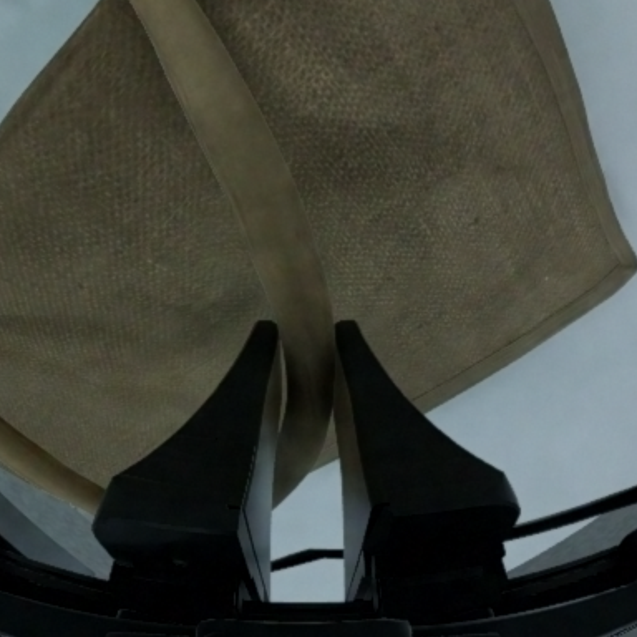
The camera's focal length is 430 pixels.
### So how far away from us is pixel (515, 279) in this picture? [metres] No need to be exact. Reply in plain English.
In this image, the depth of pixel (515, 279) is roughly 0.20 m.

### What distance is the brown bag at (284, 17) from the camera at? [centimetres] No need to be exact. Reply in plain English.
The brown bag at (284, 17) is at a depth of 11 cm.

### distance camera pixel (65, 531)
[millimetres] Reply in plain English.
The camera is separated from pixel (65, 531) by 1498 mm.

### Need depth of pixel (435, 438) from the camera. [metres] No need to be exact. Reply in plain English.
From the viewpoint of this photo, pixel (435, 438) is 0.07 m away.

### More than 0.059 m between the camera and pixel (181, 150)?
yep

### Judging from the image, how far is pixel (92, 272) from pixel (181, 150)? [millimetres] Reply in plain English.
Pixel (92, 272) and pixel (181, 150) are 59 mm apart.

